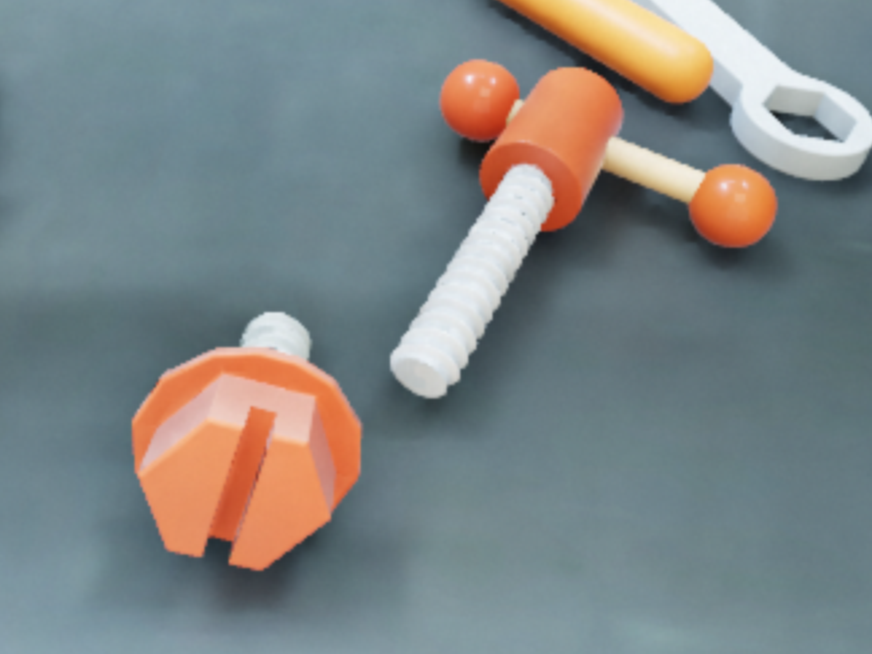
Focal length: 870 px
(1) how wide the red screw at pixel (x=205, y=440) is (centimetres)? Roughly is fine. Leave out the unit.
Solution: 3
(2) Is the red screw at pixel (x=205, y=440) or the toy wrench the nearer one?
Solution: red screw
